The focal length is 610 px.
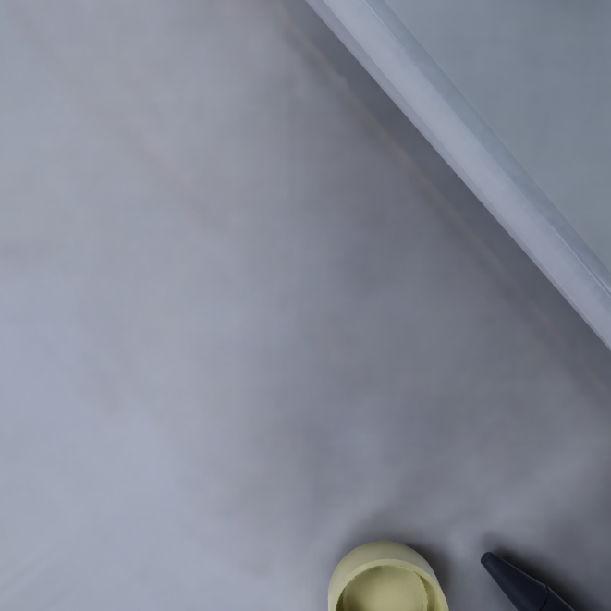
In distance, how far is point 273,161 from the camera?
0.172 metres

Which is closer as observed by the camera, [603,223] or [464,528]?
[603,223]

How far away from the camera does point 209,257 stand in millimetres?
173

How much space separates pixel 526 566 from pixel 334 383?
7.3 centimetres

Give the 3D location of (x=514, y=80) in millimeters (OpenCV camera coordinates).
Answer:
(41, -44, 119)

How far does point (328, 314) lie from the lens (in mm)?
172

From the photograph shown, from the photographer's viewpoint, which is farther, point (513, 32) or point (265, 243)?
point (265, 243)

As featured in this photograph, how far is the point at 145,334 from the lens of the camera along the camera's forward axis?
17.3 cm

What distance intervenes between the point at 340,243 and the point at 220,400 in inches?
2.20

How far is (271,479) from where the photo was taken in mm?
173

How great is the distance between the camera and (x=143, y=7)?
173 millimetres

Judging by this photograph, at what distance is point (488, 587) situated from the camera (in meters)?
0.172

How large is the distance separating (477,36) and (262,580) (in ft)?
0.483

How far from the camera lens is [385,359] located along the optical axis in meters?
0.172

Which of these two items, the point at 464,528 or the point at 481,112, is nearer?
the point at 481,112

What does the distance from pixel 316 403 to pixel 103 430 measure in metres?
0.061

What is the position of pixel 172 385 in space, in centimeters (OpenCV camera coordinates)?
(-3.8, 2.3, 17.3)
